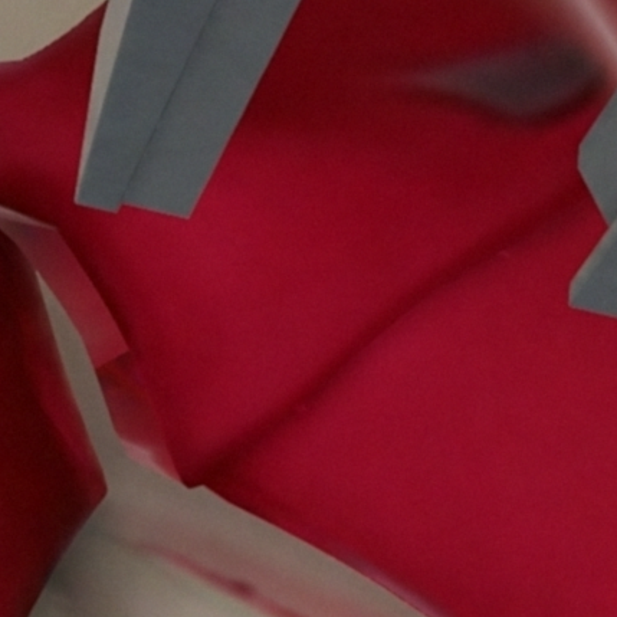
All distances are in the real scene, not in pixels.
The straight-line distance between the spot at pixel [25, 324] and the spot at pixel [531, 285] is 78 millimetres.
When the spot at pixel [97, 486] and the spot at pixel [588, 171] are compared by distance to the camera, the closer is the spot at pixel [588, 171].
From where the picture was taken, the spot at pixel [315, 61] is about 563 millimetres away.
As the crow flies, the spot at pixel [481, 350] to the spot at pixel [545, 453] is 21 millimetres.
